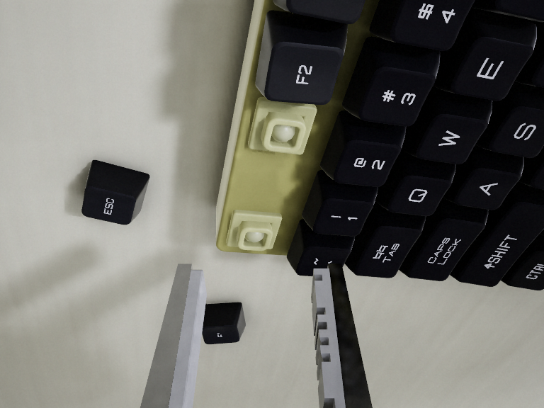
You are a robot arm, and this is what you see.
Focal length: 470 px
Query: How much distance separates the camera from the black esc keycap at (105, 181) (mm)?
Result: 144
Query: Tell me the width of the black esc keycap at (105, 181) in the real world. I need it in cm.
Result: 1.9
